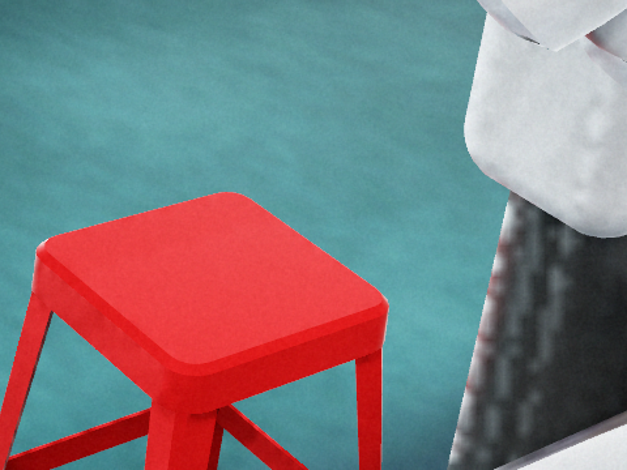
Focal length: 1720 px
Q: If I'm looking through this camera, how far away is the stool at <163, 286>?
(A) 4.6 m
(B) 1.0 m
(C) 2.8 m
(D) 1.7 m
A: D
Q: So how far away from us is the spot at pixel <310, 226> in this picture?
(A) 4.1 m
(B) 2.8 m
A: B
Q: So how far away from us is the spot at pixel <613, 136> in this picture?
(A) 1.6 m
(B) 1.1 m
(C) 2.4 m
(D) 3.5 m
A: B
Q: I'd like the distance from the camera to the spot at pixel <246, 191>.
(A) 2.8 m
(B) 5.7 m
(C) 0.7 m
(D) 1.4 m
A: A
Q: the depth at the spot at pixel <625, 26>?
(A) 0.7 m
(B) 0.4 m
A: A
